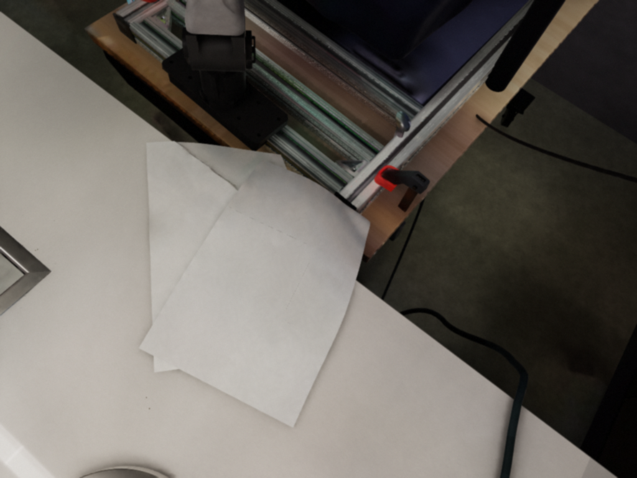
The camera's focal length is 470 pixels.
The range from the camera to the power cord at column 524, row 381 is 50.2 centimetres.
Measured from the camera, point column 25, row 106 is 58.0 centimetres away.
From the paper sheet at column 242, row 348 to the power cord at column 524, row 381 it is 30.4 centimetres.
Seen from the camera, the paper sheet at column 242, row 348 lies at a depth of 48.6 centimetres.
The range from the camera to point column 586, row 299 is 151.8 centimetres.
Of point column 410, row 202 and point column 519, row 278, the one with the larger depth is point column 519, row 278.
The Euclidean distance from point column 180, row 333 to point column 410, row 202 measures 36.3 centimetres.
